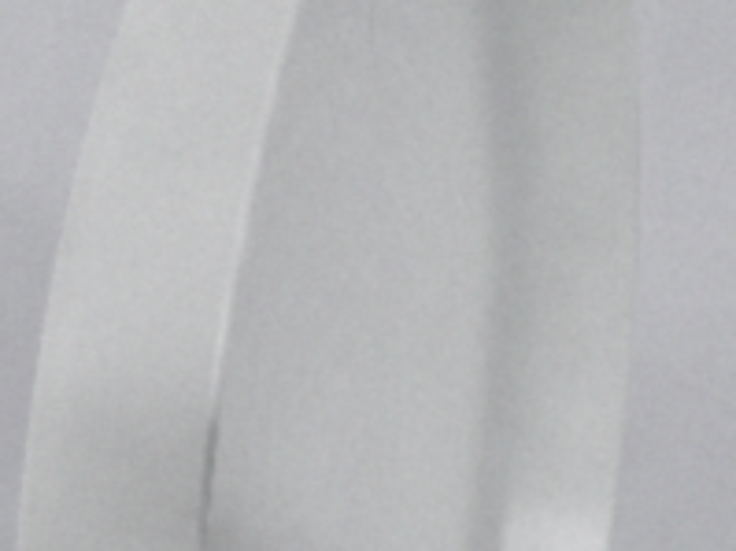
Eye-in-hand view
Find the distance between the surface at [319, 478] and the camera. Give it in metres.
I'd estimate 0.248 metres.
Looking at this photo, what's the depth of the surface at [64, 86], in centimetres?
About 51.2 centimetres from the camera.
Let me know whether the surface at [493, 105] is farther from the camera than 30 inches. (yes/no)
no
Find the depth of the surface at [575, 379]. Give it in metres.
0.334 metres.
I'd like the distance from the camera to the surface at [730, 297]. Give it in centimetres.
Estimated at 64.8 centimetres.
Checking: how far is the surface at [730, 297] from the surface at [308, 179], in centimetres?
It comes to 42.9 centimetres.
